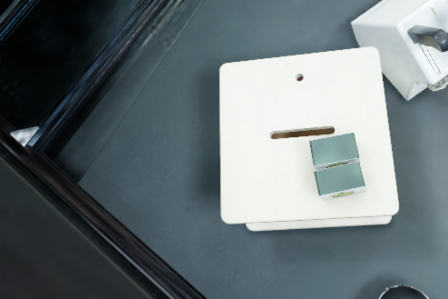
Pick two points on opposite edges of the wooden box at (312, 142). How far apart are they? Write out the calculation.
Physical span ≈ 15.0 cm
Opposite edges: (220, 153), (389, 134)
Span in the image = √((389 − 220)² + (153 − 134)²) = 170 px
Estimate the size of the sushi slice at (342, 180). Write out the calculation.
Physical span ≈ 3.6 cm
Opposite edges: (317, 186), (363, 176)
Span in the image = √((363 − 317)² + (186 − 176)²) = 47 px
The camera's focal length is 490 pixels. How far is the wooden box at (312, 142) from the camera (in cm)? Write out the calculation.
Distance from the camera = focal length × physical span / span in the image = 490 × 15.0 / 170 = 43.2 cm
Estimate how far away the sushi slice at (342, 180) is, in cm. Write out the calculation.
Distance from the camera = focal length × physical span / span in the image = 490 × 3.6 / 47 = 37.5 cm
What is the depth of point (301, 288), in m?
0.50
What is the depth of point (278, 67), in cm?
46.0
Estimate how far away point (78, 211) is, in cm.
55.5
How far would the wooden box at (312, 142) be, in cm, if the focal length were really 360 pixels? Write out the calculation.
Distance from the camera = focal length × physical span / span in the image = 360 × 15.0 / 170 = 31.8 cm
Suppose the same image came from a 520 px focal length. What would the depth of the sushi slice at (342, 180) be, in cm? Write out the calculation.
Distance from the camera = focal length × physical span / span in the image = 520 × 3.6 / 47 = 39.8 cm
